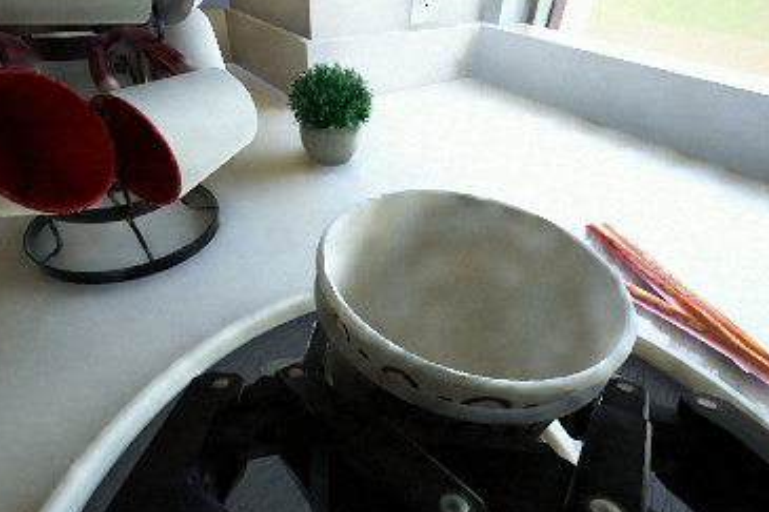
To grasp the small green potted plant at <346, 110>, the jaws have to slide left.
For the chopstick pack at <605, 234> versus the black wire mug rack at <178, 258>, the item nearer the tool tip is the black wire mug rack.
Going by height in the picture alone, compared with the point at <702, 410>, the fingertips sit higher.
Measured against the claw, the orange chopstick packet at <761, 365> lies right.
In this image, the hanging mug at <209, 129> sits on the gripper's left.
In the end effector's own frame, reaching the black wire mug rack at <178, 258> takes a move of 21.0 cm to the left, 2.9 cm down and 24.9 cm forward.
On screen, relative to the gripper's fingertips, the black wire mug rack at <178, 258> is higher.
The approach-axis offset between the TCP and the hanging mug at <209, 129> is 19.6 cm.
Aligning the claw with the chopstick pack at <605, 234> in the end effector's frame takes 25.5 cm to the right and 2.0 cm down.
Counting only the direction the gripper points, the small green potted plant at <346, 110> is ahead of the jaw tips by 41.0 cm.
